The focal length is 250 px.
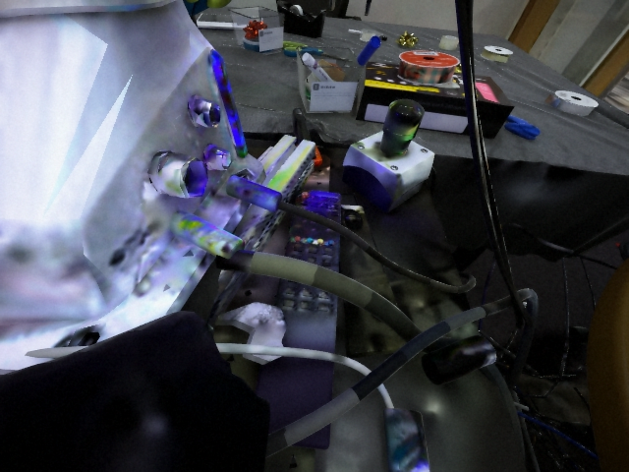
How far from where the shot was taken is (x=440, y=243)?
0.901 ft

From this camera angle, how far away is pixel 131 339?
0.095 metres

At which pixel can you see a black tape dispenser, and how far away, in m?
(296,24), 0.752 m

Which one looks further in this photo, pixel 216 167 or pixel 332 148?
pixel 332 148

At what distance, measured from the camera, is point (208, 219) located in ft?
0.537

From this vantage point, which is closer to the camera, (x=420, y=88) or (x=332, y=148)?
(x=332, y=148)

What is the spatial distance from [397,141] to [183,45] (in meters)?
0.205

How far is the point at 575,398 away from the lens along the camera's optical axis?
0.834 meters

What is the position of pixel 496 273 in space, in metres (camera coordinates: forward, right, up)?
(1.135, 0.836, -0.173)

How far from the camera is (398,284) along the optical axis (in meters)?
0.238

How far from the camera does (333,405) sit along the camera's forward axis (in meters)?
0.115

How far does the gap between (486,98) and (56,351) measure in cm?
55.7

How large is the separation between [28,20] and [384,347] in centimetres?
24.5

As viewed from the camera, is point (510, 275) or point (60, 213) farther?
point (510, 275)

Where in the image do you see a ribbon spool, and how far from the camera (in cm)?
[429,61], 41.1 cm

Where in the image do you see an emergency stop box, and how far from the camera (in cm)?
(380, 180), 27.6 cm

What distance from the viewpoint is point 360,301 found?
0.145 m

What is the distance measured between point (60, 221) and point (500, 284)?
1.383 m

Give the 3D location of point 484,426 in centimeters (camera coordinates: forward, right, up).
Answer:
(17.2, 11.8, -13.2)

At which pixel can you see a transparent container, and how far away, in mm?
(337, 86), 411 mm

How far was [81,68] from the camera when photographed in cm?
9.5
